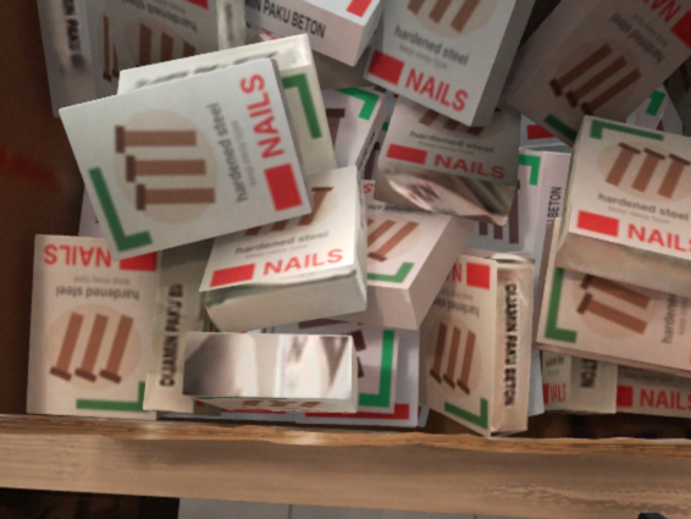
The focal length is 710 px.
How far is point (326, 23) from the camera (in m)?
0.344
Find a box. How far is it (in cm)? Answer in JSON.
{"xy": [645, 227], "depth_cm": 32.9}
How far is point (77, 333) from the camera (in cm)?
36.4
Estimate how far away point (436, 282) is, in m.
0.345
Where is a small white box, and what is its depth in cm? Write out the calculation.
Position in the image: (191, 136)
Edge pixels: (85, 186), (295, 133)
Apparent size = √((295 - 85)² + (186 - 133)²) = 217 px
True size ≈ 9.3 cm
Depth = focal length × true size / apparent size = 710 × 9.3 / 217 = 30.4 cm
